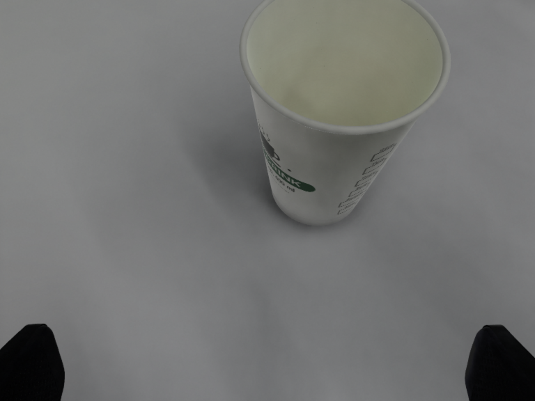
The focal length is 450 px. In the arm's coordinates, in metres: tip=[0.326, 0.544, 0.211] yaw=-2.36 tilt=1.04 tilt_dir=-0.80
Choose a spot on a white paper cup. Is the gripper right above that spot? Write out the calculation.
White paper cup: pixel (367, 56)
Going straight down, the gripper lands at: (262, 395)
Error right in the image ≈ 0.054 m
Error up in the image ≈ 0.154 m
Image right, in the arm's axes = (cos(yaw), sin(yaw)) = (cos(-2.36), sin(-2.36)) = (-0.710, -0.704)
Image up, in the arm's axes = (-sin(yaw), cos(yaw)) = (0.704, -0.710)
Move = error right · image right + error up · image up = 0.054 · (-0.710, -0.704) + 0.154 · (0.704, -0.710) = (0.070, -0.147) m
New position = tip + move = (0.326, 0.544) + (0.070, -0.147) = (0.396, 0.397) m
Length of the move = √(0.070² + (-0.147)²) = 0.163 m
Lined up (within 0.02 m)? 0.163 ≥ 0.02, so no
